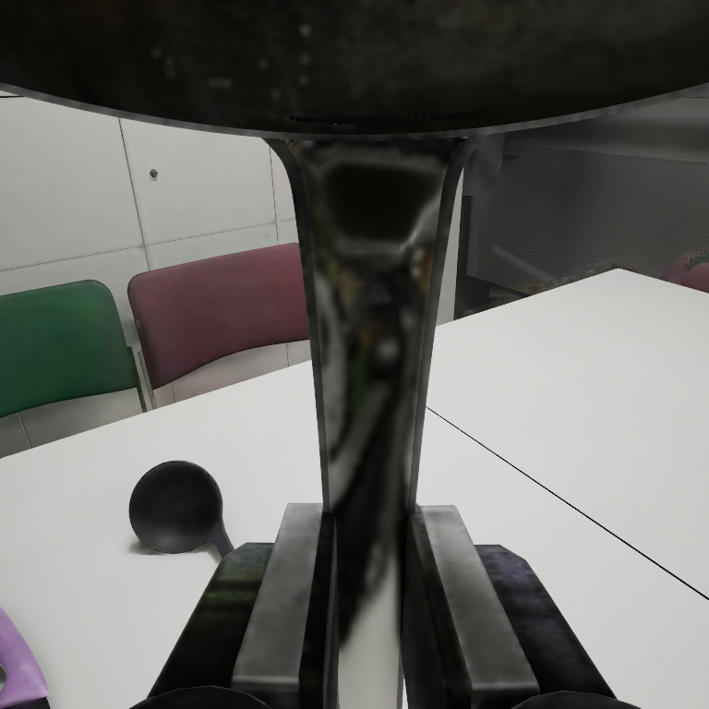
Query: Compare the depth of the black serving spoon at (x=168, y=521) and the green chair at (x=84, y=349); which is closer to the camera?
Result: The black serving spoon
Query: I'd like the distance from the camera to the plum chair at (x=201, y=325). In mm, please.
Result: About 1307 millimetres
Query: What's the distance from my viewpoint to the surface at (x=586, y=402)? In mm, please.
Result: About 764 millimetres
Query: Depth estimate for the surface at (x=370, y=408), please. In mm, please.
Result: About 61 millimetres
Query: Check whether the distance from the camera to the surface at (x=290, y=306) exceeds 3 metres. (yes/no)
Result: No
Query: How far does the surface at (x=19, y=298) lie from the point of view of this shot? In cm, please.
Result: About 111.5 centimetres
